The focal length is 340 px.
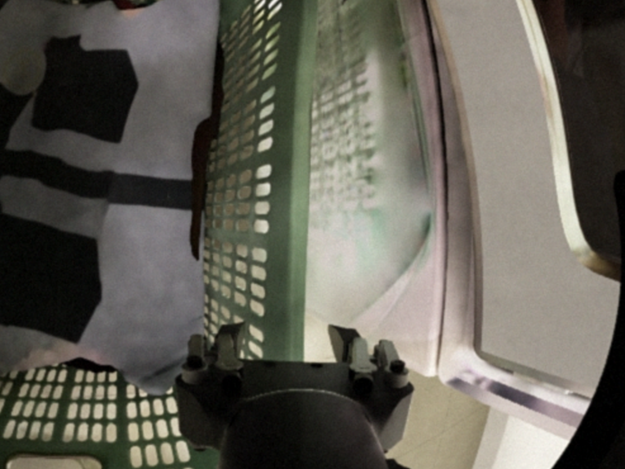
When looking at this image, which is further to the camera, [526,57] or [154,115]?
[154,115]

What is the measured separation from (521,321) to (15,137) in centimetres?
51.1

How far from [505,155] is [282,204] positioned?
0.500 ft

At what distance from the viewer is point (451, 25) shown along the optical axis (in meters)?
0.186

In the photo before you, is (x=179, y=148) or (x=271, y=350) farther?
(x=179, y=148)

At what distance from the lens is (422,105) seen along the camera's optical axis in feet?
0.926

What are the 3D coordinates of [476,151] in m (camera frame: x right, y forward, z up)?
(0.109, 0.202, 0.055)

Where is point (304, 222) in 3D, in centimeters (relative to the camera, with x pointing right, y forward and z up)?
(-0.5, 22.1, 0.8)

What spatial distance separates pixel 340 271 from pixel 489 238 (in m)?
0.233

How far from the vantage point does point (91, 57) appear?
10.99 inches

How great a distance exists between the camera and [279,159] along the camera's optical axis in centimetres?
23.4

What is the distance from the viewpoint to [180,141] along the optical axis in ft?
1.137

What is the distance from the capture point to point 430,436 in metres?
0.832

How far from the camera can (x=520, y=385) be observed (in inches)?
8.04

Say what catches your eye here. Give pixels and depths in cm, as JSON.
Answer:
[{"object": "green laundry basket", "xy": [282, 268], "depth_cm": 22.9}, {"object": "dark brown garment", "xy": [207, 131], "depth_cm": 33.9}]

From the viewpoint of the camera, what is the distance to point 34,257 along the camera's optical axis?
268mm

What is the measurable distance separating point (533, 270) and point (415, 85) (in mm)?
198

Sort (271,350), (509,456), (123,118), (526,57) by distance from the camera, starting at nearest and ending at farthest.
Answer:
(526,57)
(271,350)
(123,118)
(509,456)
